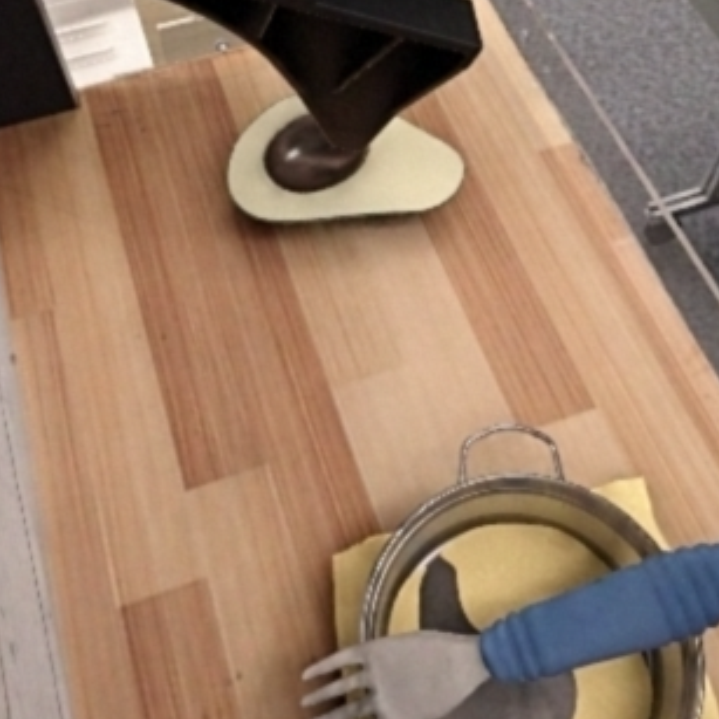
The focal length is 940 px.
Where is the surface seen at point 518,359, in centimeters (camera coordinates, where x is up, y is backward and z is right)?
(0.1, -36.2, 6.1)

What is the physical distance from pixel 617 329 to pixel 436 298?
0.071 metres

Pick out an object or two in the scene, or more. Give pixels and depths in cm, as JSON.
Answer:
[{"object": "blue-handled utensil", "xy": [685, 577], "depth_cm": 27.7}]

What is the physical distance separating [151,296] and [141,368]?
0.032m

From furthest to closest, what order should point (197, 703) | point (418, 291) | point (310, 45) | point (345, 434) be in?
point (418, 291)
point (345, 434)
point (197, 703)
point (310, 45)

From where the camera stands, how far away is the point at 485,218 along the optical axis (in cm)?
39.1

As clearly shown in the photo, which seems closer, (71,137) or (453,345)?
(453,345)

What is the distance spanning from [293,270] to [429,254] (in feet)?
0.184

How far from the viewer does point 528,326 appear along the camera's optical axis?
368 millimetres

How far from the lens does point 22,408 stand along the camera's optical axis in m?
0.354

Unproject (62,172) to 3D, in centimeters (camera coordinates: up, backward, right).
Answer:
(8.2, -40.2, -13.0)

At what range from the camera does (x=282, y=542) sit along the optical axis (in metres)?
0.332

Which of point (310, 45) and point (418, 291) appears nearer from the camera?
point (310, 45)

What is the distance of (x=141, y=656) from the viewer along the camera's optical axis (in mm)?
316

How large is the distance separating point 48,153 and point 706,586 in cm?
31.1

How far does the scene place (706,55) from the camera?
4.028ft

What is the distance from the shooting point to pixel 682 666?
0.286 m

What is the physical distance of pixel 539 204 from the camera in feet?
1.291
